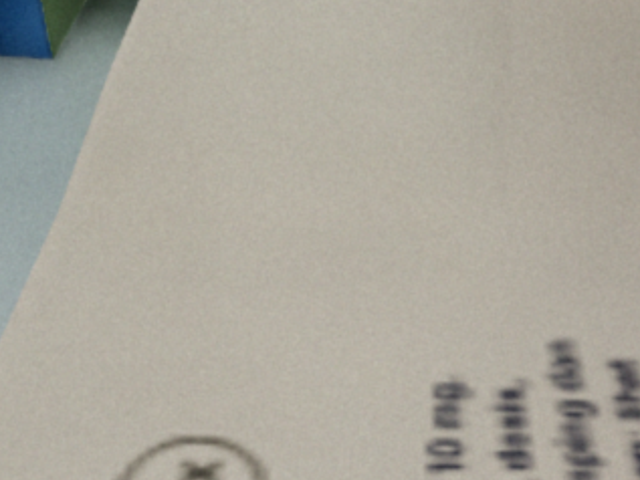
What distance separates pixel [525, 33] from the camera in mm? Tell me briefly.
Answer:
Maybe 164 mm.
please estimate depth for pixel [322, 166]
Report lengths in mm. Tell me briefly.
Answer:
It's roughly 137 mm from the lens.
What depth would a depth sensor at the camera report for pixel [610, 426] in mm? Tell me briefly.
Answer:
Maybe 101 mm.
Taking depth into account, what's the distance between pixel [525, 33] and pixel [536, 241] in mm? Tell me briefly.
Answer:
It's about 50 mm.
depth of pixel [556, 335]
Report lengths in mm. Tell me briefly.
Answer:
111 mm or so.
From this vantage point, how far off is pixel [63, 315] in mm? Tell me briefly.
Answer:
About 116 mm.
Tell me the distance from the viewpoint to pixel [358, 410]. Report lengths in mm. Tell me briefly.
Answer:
Maybe 104 mm.
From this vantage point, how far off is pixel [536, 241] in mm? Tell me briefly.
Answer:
Depth: 124 mm.
